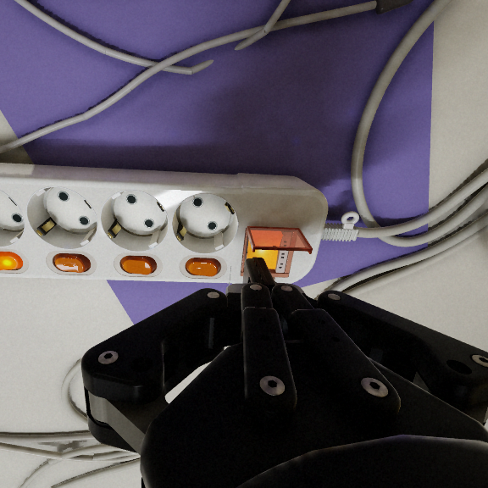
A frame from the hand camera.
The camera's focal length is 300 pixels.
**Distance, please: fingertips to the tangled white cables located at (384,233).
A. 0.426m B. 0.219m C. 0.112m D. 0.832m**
C. 0.112m

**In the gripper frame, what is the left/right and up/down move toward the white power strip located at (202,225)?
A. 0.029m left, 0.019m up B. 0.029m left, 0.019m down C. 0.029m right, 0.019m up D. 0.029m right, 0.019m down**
A. 0.029m left, 0.019m up

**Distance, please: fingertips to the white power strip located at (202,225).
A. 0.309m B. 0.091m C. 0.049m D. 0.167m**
C. 0.049m

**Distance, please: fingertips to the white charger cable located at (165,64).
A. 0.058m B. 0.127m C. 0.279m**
B. 0.127m

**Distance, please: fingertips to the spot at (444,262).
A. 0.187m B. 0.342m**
A. 0.187m

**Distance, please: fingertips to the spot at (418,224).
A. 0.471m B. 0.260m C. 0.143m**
C. 0.143m

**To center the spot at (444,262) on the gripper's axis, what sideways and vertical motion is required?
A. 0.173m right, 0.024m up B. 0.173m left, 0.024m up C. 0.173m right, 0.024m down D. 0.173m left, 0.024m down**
C. 0.173m right, 0.024m down

